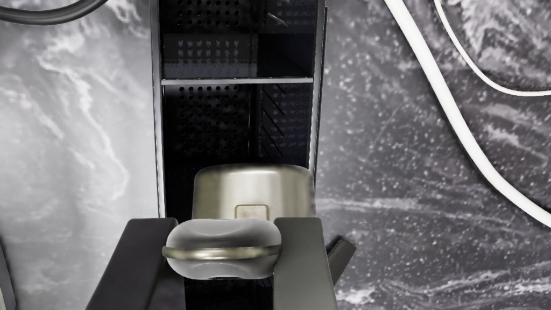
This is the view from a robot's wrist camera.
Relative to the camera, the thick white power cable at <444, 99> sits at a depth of 13.3 inches.
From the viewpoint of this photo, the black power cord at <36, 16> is 9.7 inches away.
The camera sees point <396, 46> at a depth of 12.8 inches.
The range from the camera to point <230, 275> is 2.7 inches.
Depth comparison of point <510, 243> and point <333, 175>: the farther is point <510, 243>.
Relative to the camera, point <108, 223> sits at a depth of 12.5 inches.
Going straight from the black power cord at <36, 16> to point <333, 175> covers 7.6 inches.
